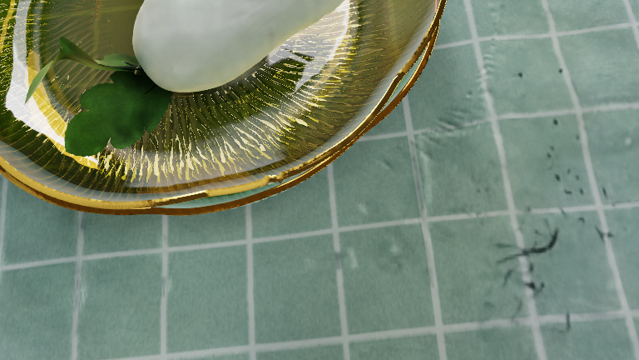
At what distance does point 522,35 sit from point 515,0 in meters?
0.021

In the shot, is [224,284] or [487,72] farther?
[487,72]

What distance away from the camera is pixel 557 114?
0.314 metres

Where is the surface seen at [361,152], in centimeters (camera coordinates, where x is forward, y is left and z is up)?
(31.9, -2.0, 1.3)

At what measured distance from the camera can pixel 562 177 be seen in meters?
0.304

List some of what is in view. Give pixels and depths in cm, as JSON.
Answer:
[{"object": "white radish", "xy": [218, 53], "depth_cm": 28.4}]

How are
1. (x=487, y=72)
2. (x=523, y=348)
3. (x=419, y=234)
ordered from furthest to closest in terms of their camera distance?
(x=487, y=72) → (x=419, y=234) → (x=523, y=348)

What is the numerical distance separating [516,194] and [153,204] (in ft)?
0.513

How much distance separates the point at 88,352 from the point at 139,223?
0.198 feet

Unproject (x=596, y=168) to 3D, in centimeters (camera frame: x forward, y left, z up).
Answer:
(30.5, -12.6, 0.5)

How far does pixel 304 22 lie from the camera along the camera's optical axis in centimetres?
30.3

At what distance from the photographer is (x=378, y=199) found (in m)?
0.304

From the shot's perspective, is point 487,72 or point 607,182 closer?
point 607,182

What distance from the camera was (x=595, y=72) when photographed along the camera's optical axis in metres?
0.323

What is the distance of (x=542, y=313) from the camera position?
0.908 feet

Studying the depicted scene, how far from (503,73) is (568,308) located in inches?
4.55

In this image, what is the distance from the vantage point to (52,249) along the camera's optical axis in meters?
0.309

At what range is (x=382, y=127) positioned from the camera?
1.064 ft
